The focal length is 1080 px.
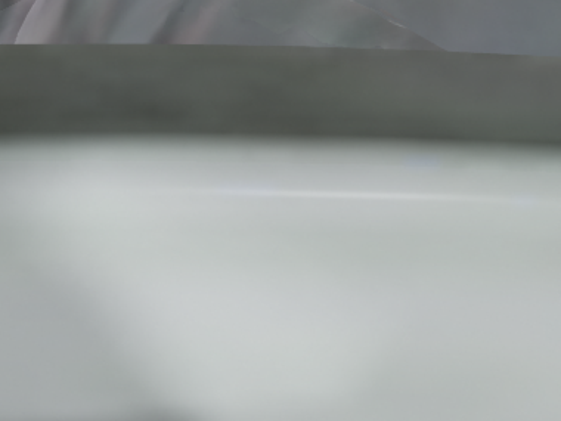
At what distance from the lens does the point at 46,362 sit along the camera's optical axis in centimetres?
6.4

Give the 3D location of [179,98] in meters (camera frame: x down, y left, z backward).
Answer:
(-0.007, 0.006, -0.063)

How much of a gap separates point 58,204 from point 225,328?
0.013 m

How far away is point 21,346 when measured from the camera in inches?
2.50

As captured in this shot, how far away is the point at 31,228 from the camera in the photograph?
5.9cm

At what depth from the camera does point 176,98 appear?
6.3 centimetres

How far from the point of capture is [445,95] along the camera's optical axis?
6.6 cm

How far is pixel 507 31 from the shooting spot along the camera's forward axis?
0.258m

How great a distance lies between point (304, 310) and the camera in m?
0.064

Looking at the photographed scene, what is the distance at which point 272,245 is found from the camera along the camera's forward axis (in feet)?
0.201

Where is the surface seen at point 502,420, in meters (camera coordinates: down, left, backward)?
(0.013, -0.014, -0.070)

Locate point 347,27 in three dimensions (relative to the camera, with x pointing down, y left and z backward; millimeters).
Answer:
(-52, -19, -318)

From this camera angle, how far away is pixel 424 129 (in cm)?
6.3
